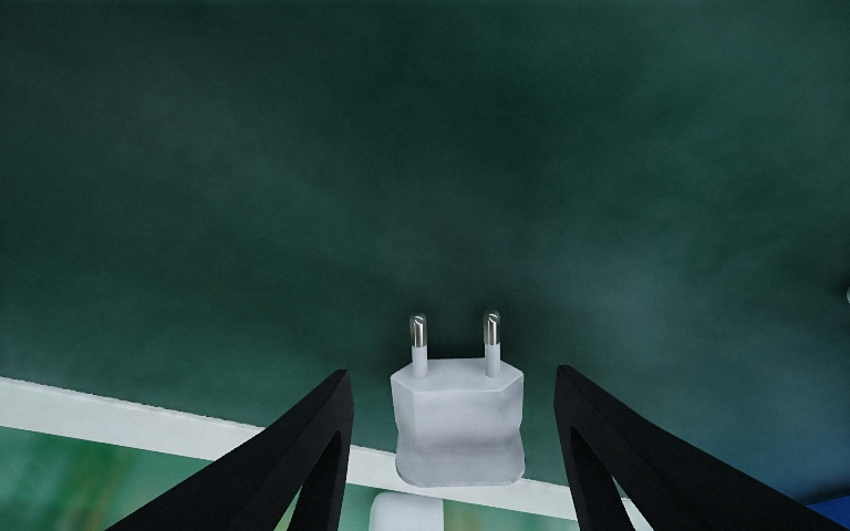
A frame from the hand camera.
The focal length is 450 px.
Q1. How far across, left or right, is the spot at (89, 385) from the jaws?
A1. Left: 4.5 inches

Q2. How far above or below the gripper's pointing line does the spot at (798, 445) sit in the in-hand camera?
A2. Down: 2.3 inches

Q3. Determine how far the end effector tips are from the spot at (836, 382).
A3. 4.7 inches

Q4. How far should the end effector advance along its axis to be level with the spot at (798, 445)?
A4. 1.4 inches

Q5. In this wrist-cam shot, is the spot at (798, 445) right of the fingers? True or false?
A5. True

Q6. Distance from the jaw tips to the spot at (89, 385) along the approach axis?
A6. 0.7 inches

